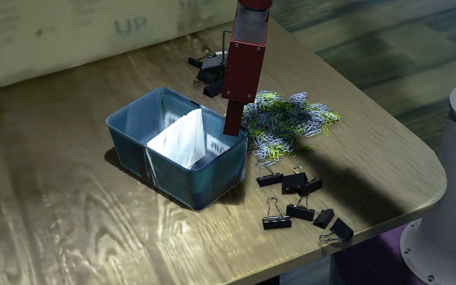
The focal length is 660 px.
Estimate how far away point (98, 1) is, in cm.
128.4
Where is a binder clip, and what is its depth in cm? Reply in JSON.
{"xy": [325, 221], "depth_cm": 96.6}
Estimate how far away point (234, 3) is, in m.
1.46
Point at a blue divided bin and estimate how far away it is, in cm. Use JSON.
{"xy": [154, 142], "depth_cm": 100.6}
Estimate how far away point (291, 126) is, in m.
1.14
